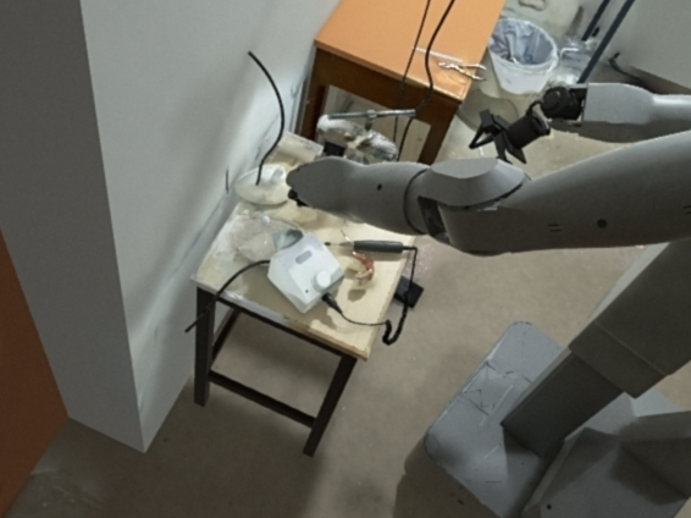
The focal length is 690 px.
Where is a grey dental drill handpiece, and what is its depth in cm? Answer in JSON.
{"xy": [376, 247], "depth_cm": 145.7}
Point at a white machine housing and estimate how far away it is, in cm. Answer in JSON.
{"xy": [309, 269], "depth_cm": 133.3}
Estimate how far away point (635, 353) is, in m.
1.244
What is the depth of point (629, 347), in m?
1.237
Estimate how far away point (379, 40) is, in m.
1.708
